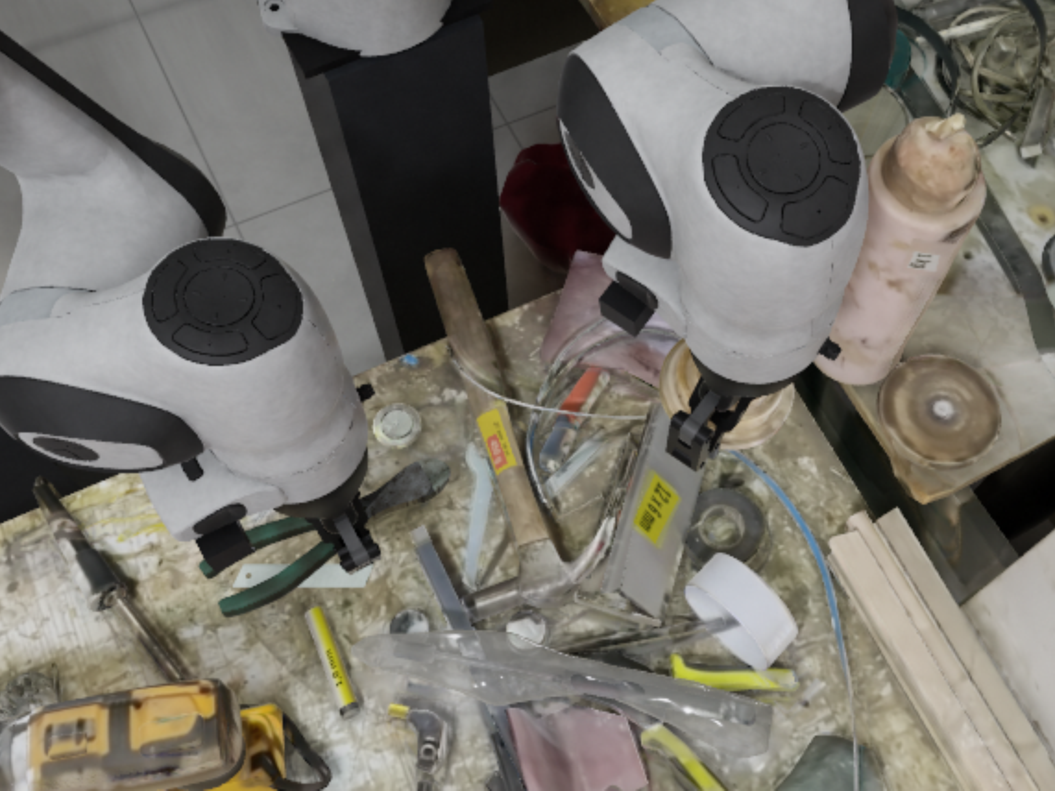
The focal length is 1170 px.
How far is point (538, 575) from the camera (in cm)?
88.8
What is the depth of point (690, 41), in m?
0.548
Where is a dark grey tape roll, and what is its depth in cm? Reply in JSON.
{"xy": [699, 547], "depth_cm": 92.2}
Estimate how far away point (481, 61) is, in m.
1.030
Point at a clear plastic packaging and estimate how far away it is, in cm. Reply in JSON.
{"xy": [485, 675], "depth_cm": 84.2}
